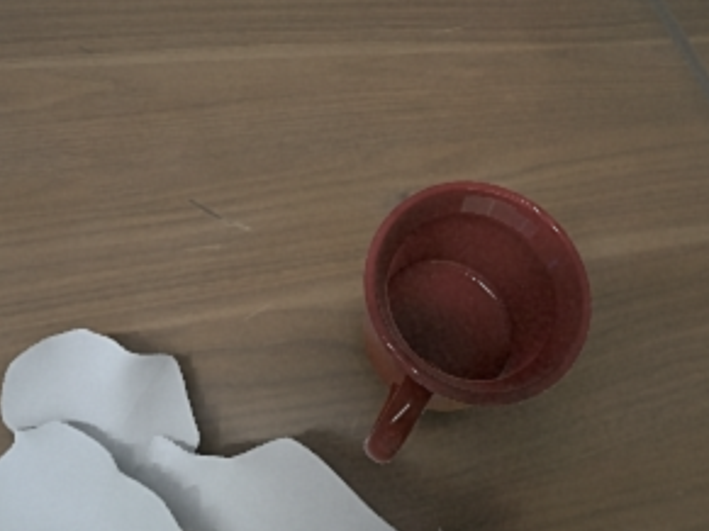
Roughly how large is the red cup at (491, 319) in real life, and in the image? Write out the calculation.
Actual size ~ 10.1 cm
Endpoints: (363, 322), (591, 317)
Size in pixels = sqrt((591 - 363)**2 + (322 - 317)**2) = 228 px
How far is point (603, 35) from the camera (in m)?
0.39
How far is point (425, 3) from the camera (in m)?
0.37
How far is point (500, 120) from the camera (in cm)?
32.7
